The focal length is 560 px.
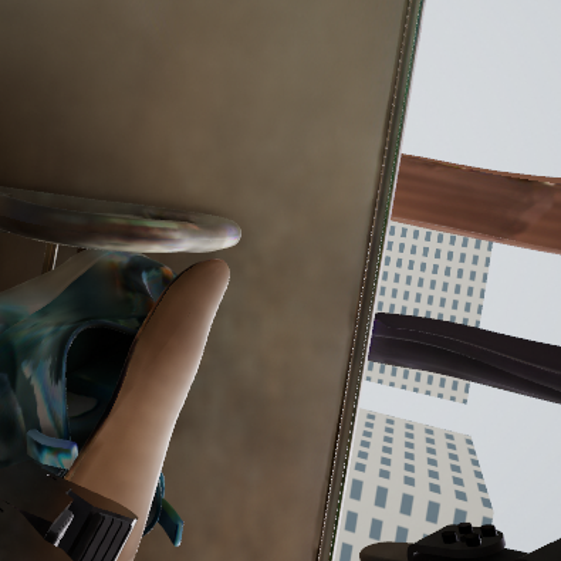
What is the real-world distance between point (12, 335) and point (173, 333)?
3.56 inches

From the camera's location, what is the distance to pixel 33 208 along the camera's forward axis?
28.1 cm

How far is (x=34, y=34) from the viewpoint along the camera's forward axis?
21.24 inches

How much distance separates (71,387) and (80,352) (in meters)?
0.037

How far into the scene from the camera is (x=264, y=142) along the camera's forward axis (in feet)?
1.625

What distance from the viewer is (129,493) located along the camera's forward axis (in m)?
0.298

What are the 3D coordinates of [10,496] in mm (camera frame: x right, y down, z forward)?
(-57, 45, 120)

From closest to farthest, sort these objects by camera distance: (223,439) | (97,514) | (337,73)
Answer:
1. (97,514)
2. (337,73)
3. (223,439)

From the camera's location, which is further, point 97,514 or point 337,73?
point 337,73

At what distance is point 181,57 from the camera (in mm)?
506

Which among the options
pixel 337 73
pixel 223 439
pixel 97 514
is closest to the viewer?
pixel 97 514

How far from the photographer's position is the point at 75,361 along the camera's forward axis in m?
0.424

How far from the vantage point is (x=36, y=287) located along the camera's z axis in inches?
13.42

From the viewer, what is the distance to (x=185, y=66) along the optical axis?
0.506 metres

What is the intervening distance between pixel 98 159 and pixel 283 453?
12.91 inches

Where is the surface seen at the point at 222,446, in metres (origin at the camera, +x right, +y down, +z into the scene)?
(-0.054, 0.150, 0.530)

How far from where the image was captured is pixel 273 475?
0.521 m

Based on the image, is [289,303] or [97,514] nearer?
[97,514]

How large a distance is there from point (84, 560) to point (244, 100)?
1.365 feet

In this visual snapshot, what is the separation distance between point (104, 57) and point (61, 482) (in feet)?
1.552

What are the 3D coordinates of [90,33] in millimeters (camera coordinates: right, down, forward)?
(-192, -249, 525)

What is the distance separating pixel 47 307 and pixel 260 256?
0.218 metres
